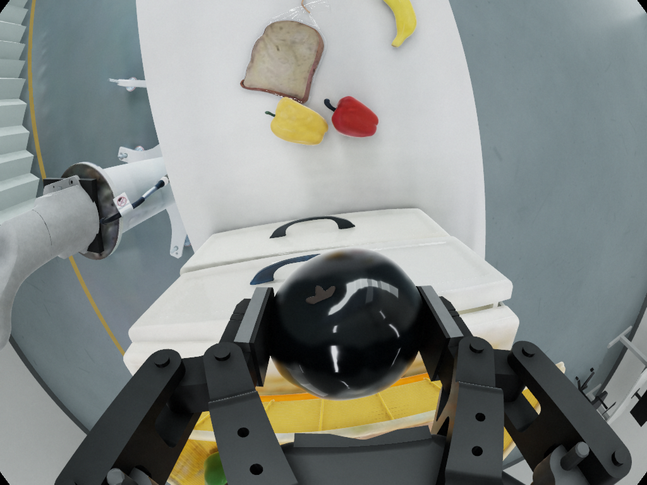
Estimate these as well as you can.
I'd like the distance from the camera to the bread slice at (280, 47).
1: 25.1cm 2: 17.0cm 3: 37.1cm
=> 3: 37.1cm
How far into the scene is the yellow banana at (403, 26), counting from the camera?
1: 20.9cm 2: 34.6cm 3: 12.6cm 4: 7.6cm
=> 2: 34.6cm
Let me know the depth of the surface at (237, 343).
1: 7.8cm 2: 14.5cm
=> 1: 7.8cm
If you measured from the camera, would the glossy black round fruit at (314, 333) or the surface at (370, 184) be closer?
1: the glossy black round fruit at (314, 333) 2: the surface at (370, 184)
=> 1: the glossy black round fruit at (314, 333)
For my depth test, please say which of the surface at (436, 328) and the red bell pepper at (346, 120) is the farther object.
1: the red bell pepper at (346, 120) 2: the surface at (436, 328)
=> 1: the red bell pepper at (346, 120)
